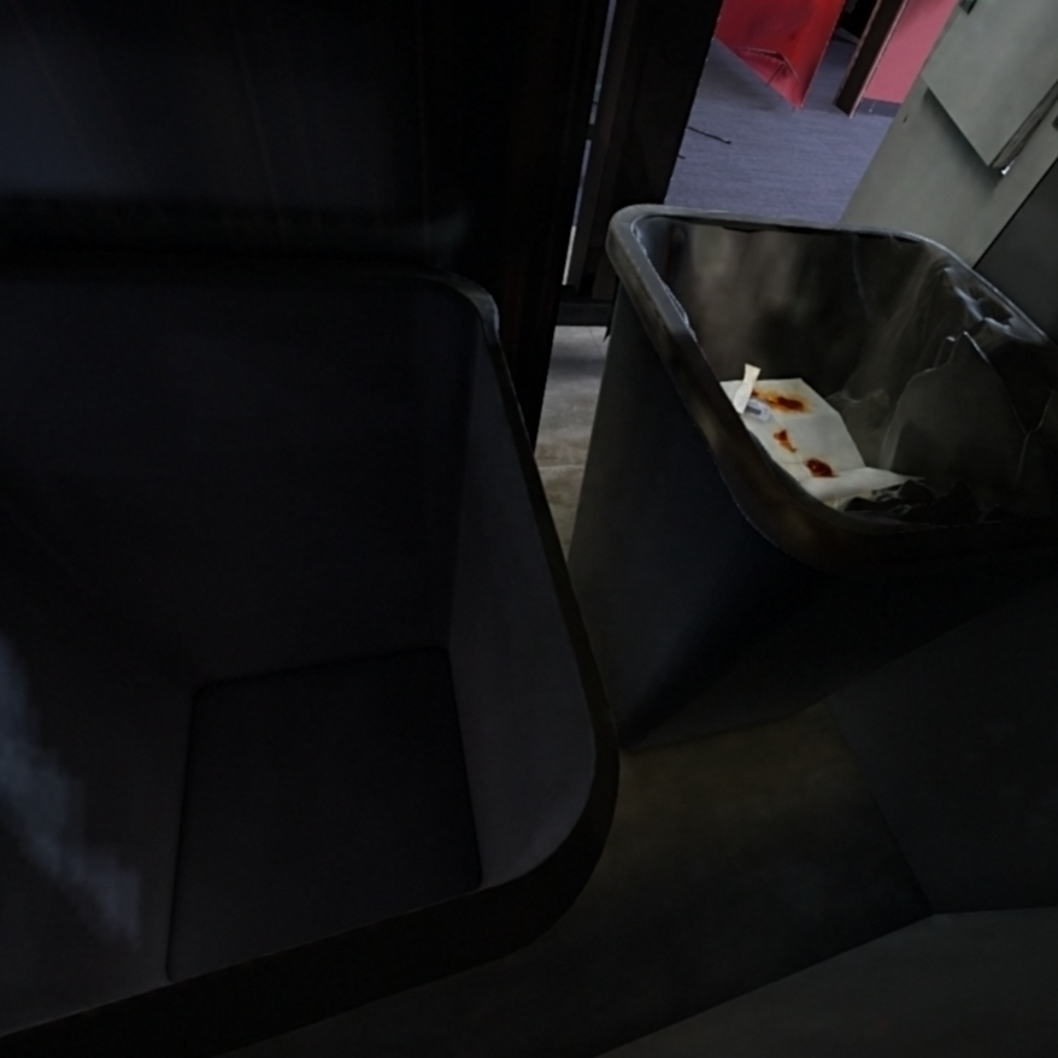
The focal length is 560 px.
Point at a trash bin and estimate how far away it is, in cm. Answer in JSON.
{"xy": [1053, 462], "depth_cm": 47.2}
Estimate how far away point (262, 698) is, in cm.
72.2
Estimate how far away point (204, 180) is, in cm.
35.0
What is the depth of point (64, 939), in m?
0.433
